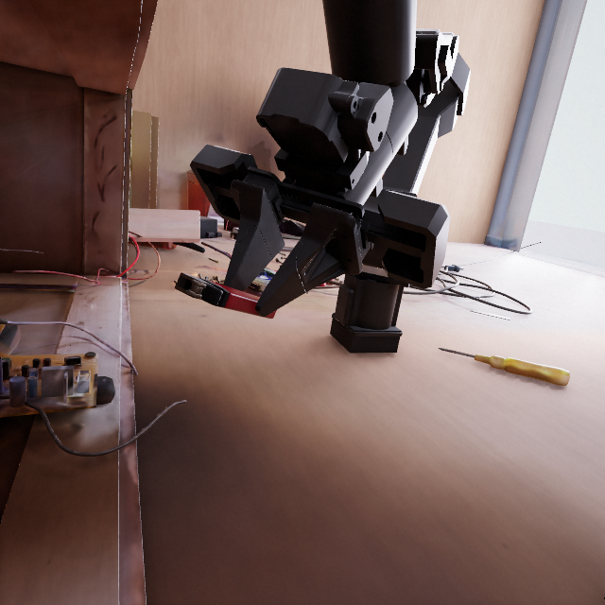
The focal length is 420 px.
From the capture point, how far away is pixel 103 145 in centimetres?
52.0

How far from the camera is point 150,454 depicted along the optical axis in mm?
266

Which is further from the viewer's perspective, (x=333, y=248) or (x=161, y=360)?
(x=161, y=360)

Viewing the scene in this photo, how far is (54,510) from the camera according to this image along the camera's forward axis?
19.5 centimetres

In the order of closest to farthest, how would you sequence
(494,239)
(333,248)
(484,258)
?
(333,248) < (484,258) < (494,239)

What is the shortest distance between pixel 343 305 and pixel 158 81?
1080 mm

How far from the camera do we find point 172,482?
0.803ft

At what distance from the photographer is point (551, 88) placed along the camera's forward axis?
163.2 centimetres

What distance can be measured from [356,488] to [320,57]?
1.440 m

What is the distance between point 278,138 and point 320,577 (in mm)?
245

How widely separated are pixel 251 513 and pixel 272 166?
132.2cm

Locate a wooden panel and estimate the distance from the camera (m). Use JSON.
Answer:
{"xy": [163, 225], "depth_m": 0.700}

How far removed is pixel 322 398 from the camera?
0.365 m

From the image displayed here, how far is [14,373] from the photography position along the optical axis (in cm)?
26.6

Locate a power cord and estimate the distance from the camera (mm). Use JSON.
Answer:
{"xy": [440, 291], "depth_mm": 773}

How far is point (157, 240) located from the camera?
0.617 metres

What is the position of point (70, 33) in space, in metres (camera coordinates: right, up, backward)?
(-0.147, 0.170, -0.265)

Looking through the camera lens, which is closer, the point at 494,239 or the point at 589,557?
the point at 589,557

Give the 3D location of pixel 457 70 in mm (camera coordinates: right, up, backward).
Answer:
(188, 282, -510)
